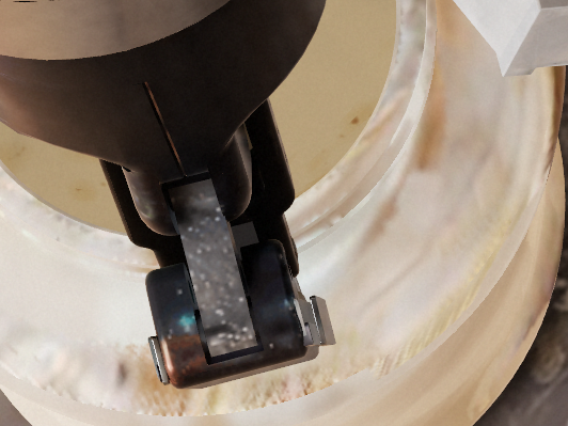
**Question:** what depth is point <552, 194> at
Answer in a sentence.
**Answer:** It's roughly 34.2 inches from the lens.

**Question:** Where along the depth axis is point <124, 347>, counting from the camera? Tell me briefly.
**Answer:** Around 27.3 inches.

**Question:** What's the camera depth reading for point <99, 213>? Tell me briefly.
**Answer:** Somewhere near 35.4 inches.

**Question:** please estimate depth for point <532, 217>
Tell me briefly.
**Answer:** Close to 28.3 inches.

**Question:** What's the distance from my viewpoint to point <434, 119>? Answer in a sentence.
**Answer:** The depth is 27.4 inches.

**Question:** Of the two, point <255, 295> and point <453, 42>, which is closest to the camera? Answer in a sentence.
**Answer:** It's point <255, 295>.

